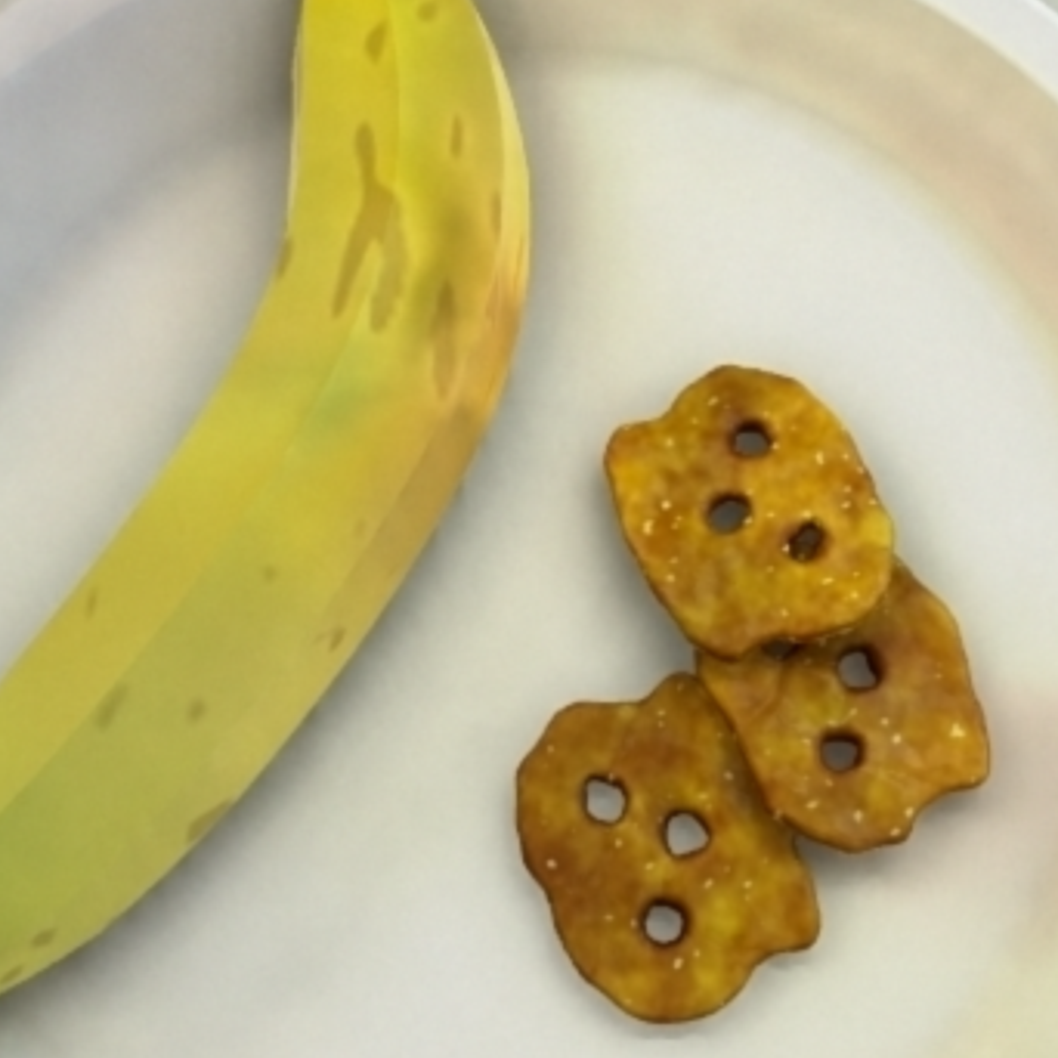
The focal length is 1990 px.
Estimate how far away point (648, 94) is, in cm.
29.8
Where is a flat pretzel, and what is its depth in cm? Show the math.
Pixel: (725, 911)
Edge pixels: (565, 708), (742, 991)
Size in pixels = √((742 − 565)² + (991 − 708)²) = 334 px
Real size ≈ 4.4 cm
Depth = focal length × real size / size in pixels = 1990 × 4.4 / 334 = 26.2 cm
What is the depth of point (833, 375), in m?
0.284
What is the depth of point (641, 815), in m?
0.260
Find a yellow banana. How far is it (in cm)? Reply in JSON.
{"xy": [412, 156], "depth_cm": 26.1}
